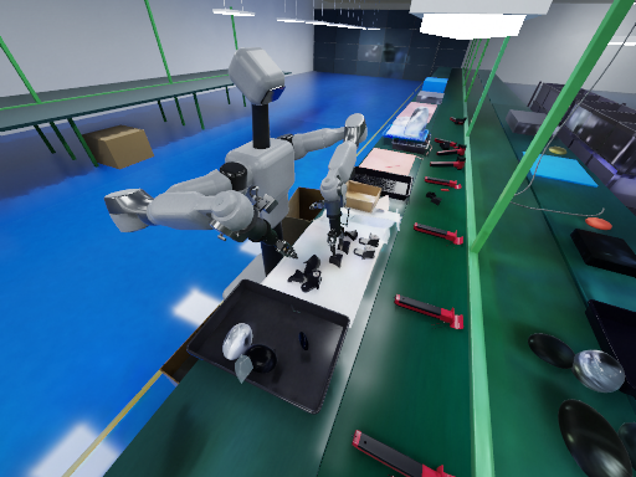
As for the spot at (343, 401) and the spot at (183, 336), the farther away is the spot at (183, 336).
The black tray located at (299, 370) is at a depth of 0.77 metres.
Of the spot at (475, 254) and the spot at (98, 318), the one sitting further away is the spot at (98, 318).
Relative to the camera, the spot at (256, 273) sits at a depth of 1.70 metres.
